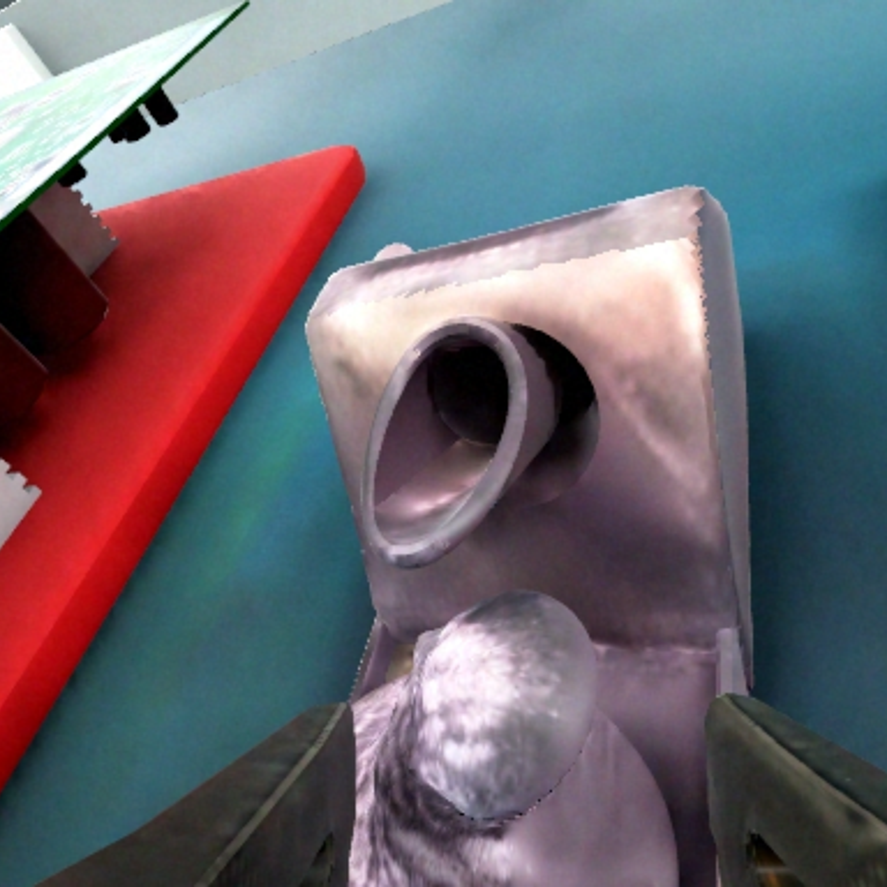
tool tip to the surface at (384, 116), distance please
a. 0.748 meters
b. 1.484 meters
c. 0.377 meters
c
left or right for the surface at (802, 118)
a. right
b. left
a
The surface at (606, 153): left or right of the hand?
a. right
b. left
a
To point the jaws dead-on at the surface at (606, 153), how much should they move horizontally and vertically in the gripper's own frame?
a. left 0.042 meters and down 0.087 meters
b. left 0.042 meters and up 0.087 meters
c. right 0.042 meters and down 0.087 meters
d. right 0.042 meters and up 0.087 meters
d
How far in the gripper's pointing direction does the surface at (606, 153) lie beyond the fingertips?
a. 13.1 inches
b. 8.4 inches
b
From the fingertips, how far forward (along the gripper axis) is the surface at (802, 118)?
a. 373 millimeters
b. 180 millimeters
b
